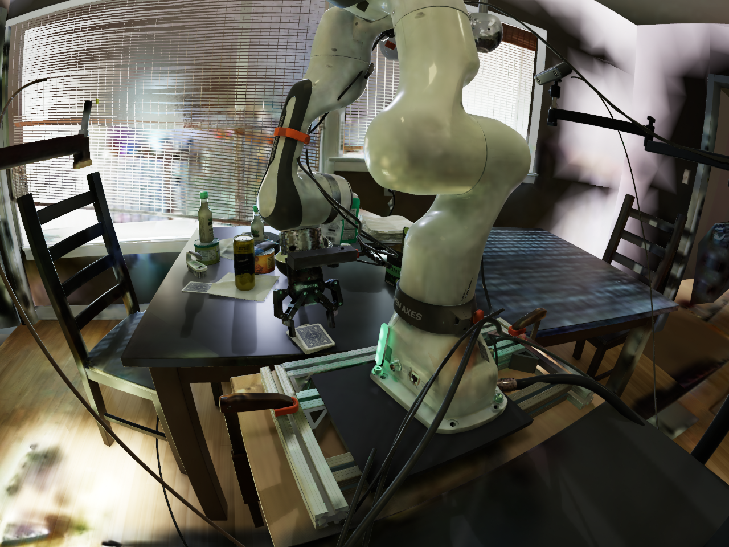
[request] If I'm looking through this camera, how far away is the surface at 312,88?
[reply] The depth is 21.5 inches.
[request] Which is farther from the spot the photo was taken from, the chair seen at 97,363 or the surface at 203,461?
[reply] The chair seen at 97,363 is further.
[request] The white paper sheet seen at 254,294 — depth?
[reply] I'd estimate 37.2 inches.
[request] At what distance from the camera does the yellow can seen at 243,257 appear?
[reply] Depth: 36.2 inches.
